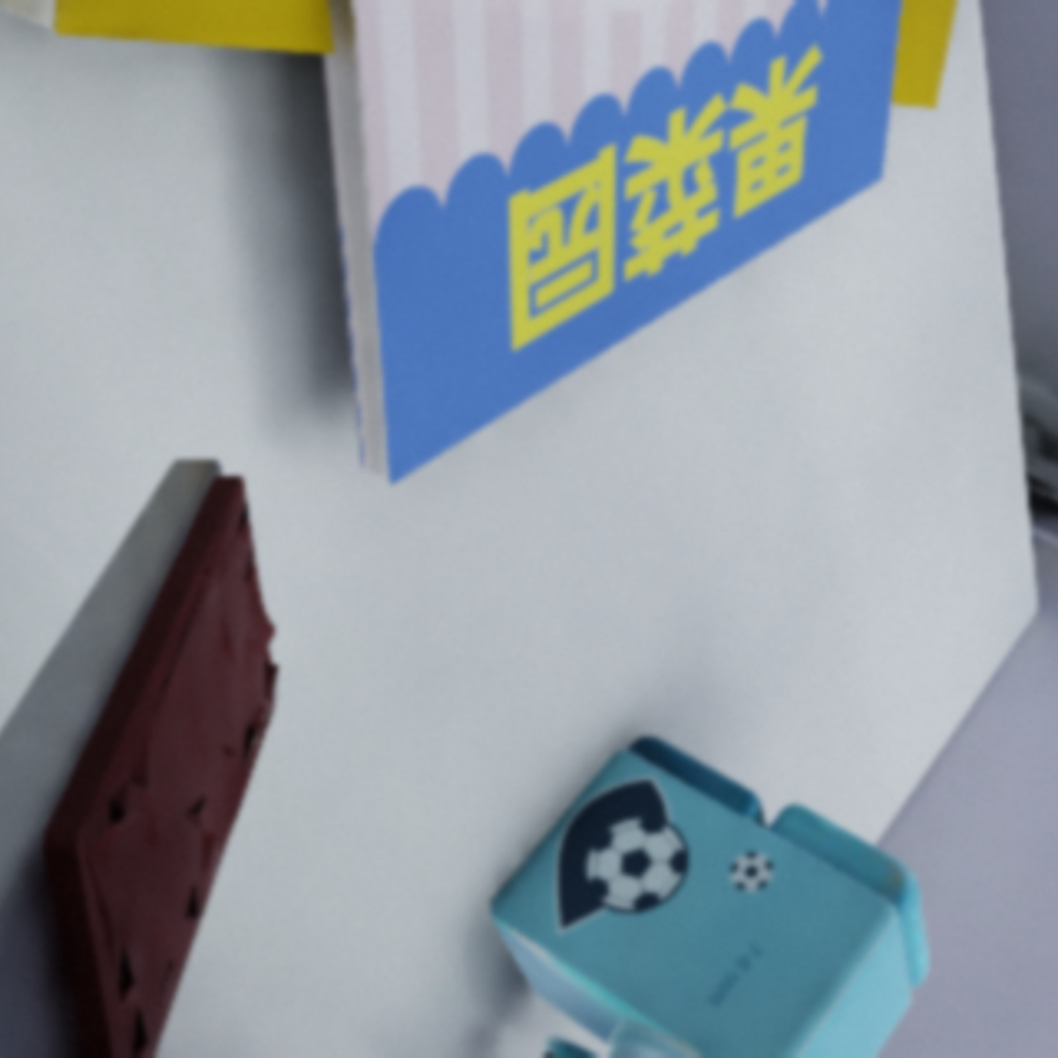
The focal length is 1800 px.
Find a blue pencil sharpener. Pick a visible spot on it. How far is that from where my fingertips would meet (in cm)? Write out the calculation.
Where the fingertips would meet: pixel (804, 588), depth ~ 14.2 cm
Blue pencil sharpener: pixel (824, 927), depth ~ 37.9 cm
Ahead = object depth - fingertip depth = 37.9 - 14.2 = 23.7 cm
Right of the fingertips ~ 1.8 cm
Down from the fingertips ~ 7.9 cm
Distance = sqrt(ahead**2 + right**2 + down**2) = sqrt(23.7**2 + 1.8**2 + 7.9**2) = 25.0 cm
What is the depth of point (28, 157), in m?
0.226
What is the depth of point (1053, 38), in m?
0.496
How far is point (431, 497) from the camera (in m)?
0.322
